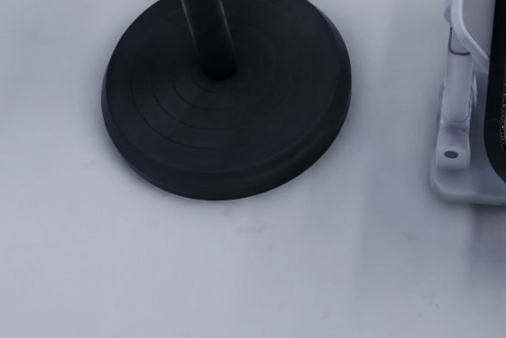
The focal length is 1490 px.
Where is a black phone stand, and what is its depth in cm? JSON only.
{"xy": [238, 111], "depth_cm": 65.7}
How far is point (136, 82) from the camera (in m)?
0.68
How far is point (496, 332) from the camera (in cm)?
60.3
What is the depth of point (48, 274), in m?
0.65
